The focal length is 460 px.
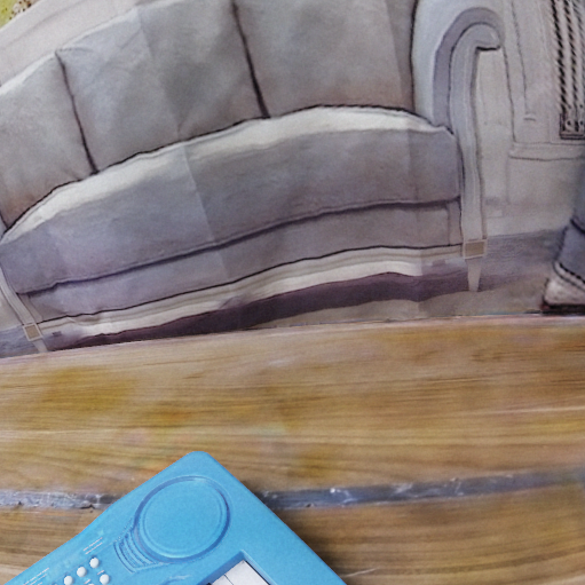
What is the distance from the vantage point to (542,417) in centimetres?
36.6

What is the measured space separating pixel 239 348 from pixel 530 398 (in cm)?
32.4

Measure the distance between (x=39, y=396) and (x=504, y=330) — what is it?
1.871ft

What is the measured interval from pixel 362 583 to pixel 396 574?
0.079 ft

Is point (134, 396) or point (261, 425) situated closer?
point (261, 425)

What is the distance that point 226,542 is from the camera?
249mm

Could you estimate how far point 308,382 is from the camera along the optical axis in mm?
459

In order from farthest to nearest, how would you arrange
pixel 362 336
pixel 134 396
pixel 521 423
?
pixel 362 336
pixel 134 396
pixel 521 423

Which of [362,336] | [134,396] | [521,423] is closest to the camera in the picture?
[521,423]

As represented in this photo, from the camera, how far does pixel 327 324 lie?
55.7cm

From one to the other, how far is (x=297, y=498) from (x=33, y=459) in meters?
0.29

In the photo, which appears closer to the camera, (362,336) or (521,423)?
(521,423)

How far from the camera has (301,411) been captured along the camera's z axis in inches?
16.56

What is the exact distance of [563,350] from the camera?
450mm

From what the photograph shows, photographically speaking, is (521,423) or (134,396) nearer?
(521,423)

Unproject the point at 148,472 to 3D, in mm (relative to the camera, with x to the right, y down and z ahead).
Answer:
(-130, 155, 374)

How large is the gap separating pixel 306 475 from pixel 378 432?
0.252 feet

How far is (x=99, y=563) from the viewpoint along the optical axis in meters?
0.24

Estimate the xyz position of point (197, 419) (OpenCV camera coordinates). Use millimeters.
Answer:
(-93, 121, 430)

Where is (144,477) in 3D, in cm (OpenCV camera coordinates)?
(-13.2, 15.8, 36.8)

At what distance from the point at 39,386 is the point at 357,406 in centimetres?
40.7

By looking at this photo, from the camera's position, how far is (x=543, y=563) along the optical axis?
240mm

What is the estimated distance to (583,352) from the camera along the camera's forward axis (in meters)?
0.44
